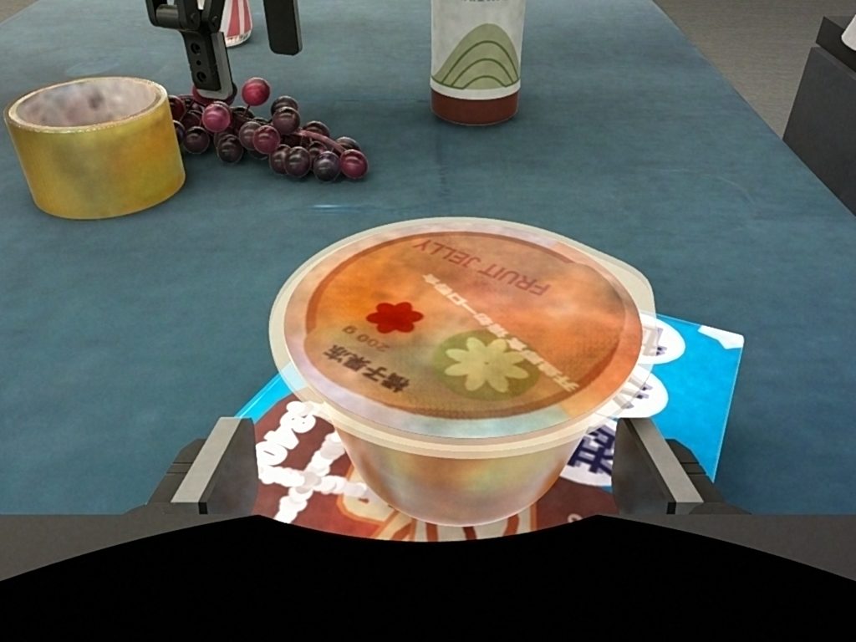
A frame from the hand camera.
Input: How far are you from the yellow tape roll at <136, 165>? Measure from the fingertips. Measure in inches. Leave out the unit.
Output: 12.5
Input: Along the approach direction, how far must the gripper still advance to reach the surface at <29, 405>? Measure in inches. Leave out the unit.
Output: 4.4
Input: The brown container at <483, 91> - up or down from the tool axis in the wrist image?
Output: up
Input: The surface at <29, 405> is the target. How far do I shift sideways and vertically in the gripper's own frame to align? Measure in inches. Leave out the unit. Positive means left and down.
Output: [6.6, 1.8]
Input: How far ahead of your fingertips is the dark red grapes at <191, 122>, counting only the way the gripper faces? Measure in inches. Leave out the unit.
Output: 14.2
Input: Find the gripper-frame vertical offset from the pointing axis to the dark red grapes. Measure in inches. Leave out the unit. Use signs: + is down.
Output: -1.9
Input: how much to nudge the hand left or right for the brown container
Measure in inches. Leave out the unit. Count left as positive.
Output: -1.5
